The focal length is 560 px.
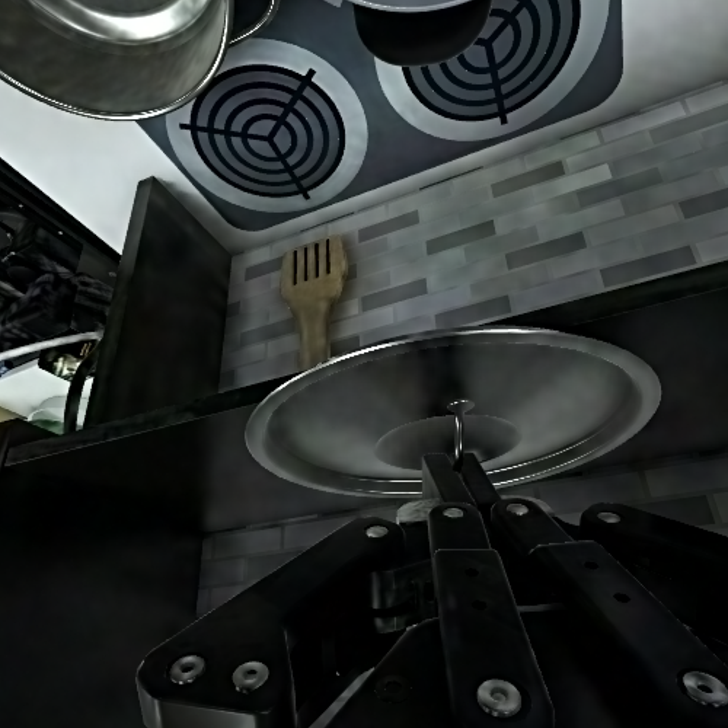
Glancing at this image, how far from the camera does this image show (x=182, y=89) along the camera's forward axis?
26.0 cm

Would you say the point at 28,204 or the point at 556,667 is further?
the point at 28,204

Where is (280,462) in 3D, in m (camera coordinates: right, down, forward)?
(-0.027, 0.032, 0.181)

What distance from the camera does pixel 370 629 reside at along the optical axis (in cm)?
11.7

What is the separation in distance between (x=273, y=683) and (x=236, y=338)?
32.3 centimetres

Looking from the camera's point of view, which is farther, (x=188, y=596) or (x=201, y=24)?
(x=188, y=596)

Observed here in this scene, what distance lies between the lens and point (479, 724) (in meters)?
0.06

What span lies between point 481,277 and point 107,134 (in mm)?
235

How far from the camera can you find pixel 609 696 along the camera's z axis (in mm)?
74

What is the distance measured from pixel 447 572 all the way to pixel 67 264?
47.8 cm

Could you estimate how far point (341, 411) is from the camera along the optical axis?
0.498 feet

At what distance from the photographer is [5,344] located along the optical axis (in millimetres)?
471

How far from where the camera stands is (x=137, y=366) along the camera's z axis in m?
0.30

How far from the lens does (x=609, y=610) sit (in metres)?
0.08

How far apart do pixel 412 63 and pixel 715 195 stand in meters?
0.18

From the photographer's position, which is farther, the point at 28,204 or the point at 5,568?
the point at 28,204

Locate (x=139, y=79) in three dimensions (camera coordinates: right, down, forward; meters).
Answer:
(-0.108, -0.136, 0.274)

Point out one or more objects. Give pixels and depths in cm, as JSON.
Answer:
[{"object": "wooden spatula", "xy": [309, 264], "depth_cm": 36.9}]
